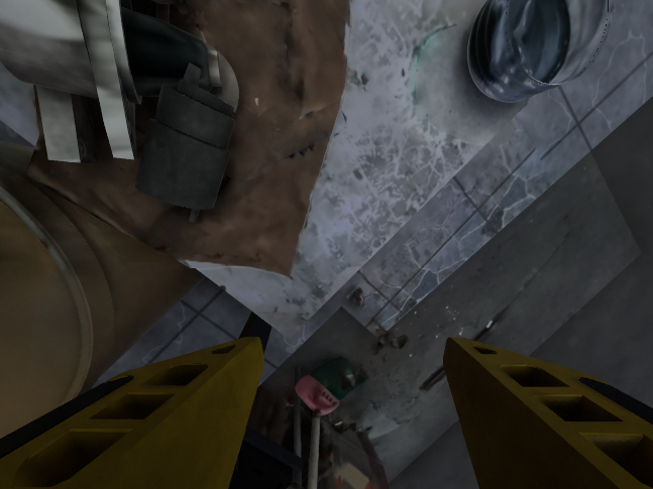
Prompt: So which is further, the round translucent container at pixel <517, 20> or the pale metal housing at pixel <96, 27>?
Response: round translucent container

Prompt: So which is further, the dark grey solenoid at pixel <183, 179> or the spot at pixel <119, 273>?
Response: spot at pixel <119, 273>

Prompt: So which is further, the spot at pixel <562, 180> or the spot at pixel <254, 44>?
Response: spot at pixel <562, 180>

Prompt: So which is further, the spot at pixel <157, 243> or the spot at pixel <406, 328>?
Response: spot at pixel <406, 328>

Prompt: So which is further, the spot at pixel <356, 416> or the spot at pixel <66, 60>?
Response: spot at pixel <356, 416>

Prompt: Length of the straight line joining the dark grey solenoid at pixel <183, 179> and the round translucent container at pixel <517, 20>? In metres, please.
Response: 0.294

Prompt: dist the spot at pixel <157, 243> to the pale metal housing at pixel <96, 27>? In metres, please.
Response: 0.151

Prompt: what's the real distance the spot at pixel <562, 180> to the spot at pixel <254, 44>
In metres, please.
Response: 1.099

